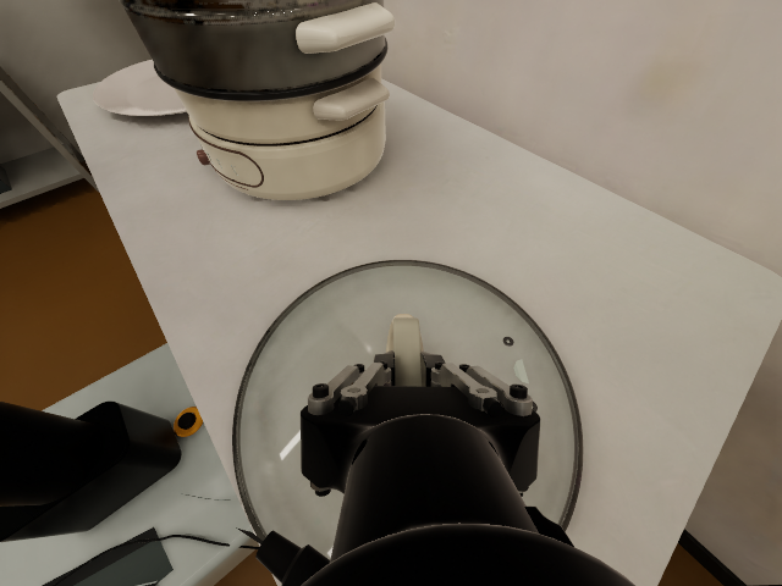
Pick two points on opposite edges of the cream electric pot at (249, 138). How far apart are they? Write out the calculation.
True span ~ 25.3 cm
Opposite edges: (195, 135), (384, 114)
Span in pixels = sqrt((384 - 195)**2 + (135 - 114)**2) = 190 px
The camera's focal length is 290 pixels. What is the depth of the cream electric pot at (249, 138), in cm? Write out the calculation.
Depth = focal length * true span / span in pixels = 290 * 25.3 / 190 = 38.6 cm
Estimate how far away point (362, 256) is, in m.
0.373
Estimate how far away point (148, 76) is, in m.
0.673
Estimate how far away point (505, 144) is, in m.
0.522
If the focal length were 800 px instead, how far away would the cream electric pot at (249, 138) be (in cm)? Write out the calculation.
Depth = focal length * true span / span in pixels = 800 * 25.3 / 190 = 106.5 cm
